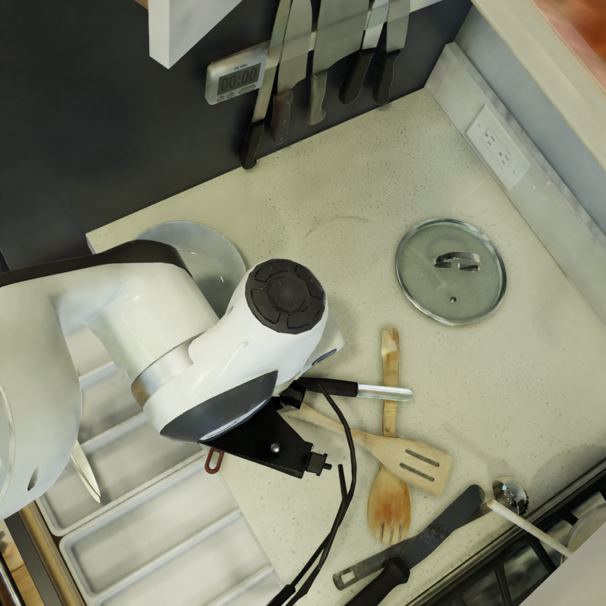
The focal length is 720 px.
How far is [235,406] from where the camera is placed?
58.3 cm

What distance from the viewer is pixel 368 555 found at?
3.066 ft

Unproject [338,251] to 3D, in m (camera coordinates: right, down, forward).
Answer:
(0.055, -0.079, 1.093)

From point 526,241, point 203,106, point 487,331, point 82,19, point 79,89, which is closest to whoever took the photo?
point 82,19

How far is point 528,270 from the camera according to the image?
1.14m

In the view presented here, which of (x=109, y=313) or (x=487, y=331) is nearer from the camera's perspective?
(x=109, y=313)

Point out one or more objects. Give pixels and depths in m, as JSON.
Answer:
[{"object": "large kitchen knife", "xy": [346, 29], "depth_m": 0.919}, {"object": "metal utensil", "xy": [366, 570], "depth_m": 0.924}, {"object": "wooden slotted spoon", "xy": [386, 486], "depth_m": 0.962}, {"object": "clear glass lid", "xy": [457, 278], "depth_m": 1.085}]

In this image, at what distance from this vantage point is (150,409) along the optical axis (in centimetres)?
58.5

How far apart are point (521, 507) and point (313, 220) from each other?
0.51 metres

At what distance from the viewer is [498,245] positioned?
3.767 ft

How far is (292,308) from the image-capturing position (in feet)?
1.88

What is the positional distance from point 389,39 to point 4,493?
0.84 metres

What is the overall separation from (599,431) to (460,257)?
13.03 inches

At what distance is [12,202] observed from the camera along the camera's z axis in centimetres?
86.6

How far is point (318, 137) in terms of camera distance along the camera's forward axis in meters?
1.16

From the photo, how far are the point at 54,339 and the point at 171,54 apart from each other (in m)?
0.24

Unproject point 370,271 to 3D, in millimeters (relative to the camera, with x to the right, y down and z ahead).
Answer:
(102, -47, 1089)

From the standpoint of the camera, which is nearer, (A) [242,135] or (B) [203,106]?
(B) [203,106]
